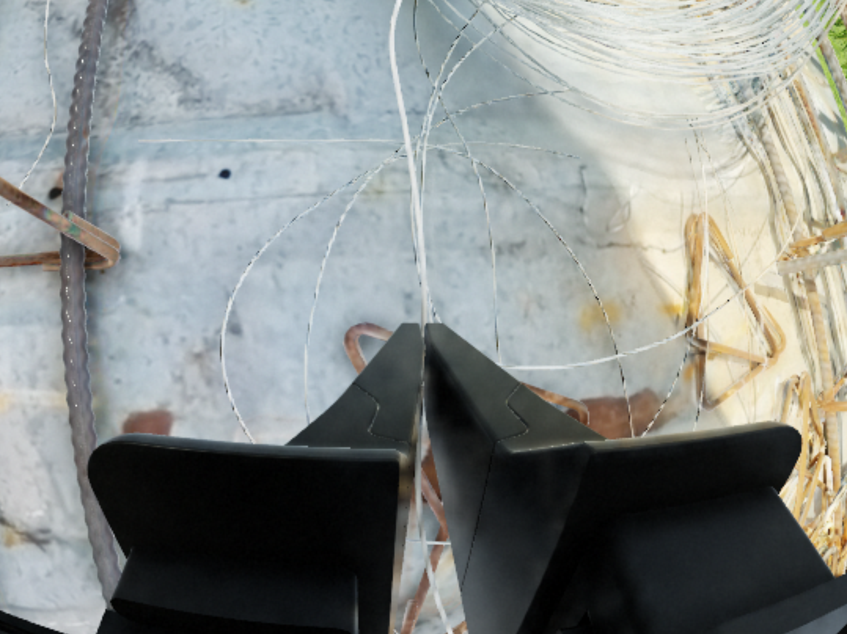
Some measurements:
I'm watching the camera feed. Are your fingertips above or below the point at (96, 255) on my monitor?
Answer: Below
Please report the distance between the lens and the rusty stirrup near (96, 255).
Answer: About 196 mm
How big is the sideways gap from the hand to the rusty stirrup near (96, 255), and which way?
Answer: 132 mm left
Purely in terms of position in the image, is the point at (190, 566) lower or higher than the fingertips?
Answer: Lower
